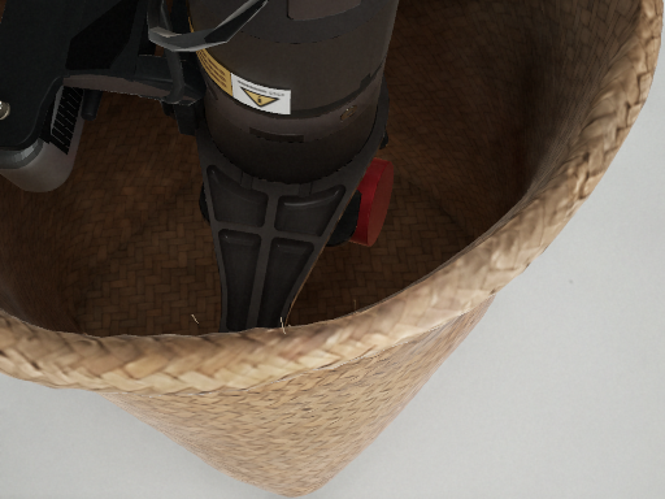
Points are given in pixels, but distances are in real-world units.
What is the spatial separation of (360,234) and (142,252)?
0.491 feet

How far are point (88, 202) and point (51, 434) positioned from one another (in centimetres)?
11.1

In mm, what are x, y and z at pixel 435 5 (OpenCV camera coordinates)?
(43, -101, 421)

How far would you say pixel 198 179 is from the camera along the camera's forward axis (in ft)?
1.735

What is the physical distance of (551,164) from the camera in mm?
265

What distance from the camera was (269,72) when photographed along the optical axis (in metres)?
0.260

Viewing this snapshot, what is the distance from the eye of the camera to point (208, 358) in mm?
228

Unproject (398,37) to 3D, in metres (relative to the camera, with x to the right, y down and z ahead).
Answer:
(0.029, -0.095, 0.453)

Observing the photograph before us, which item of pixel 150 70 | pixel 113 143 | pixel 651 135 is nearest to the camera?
pixel 150 70

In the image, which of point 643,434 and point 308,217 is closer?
point 308,217

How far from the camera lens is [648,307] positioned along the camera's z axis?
1.617ft

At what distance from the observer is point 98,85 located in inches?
11.73

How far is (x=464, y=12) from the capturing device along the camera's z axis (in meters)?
0.407

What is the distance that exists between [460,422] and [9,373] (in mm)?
272

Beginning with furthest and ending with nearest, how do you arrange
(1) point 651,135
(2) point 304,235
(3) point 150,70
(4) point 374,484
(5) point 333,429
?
(1) point 651,135
(4) point 374,484
(5) point 333,429
(2) point 304,235
(3) point 150,70

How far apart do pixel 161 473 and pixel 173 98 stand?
0.727 feet

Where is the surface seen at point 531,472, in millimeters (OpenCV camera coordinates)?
(89, 100, 455)

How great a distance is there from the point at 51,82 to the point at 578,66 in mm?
156

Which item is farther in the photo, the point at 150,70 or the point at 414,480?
the point at 414,480

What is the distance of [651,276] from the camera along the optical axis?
0.501 m

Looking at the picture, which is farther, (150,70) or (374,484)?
(374,484)

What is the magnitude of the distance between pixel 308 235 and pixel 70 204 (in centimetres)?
19.0

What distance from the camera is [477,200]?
485 millimetres
